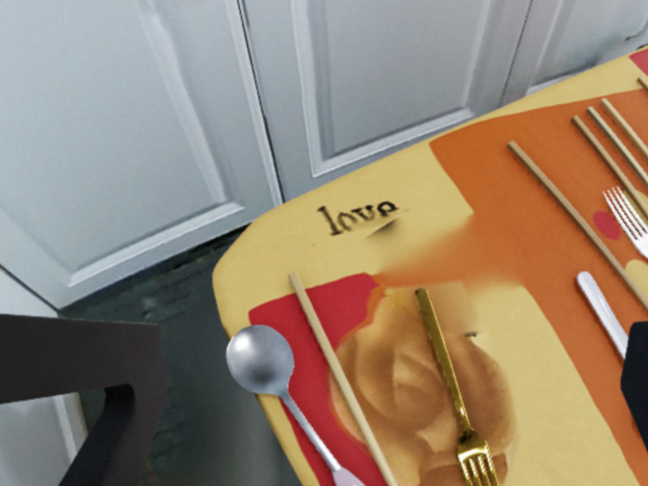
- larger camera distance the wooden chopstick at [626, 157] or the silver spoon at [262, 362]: The wooden chopstick.
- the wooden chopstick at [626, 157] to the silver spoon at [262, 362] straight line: 0.33 m.
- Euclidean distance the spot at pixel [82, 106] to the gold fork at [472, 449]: 0.53 m.
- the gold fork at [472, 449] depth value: 0.29 m.
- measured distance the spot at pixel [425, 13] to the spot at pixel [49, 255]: 0.64 m.
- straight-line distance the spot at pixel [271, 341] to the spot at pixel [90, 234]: 0.51 m.
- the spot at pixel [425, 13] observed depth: 0.64 m.
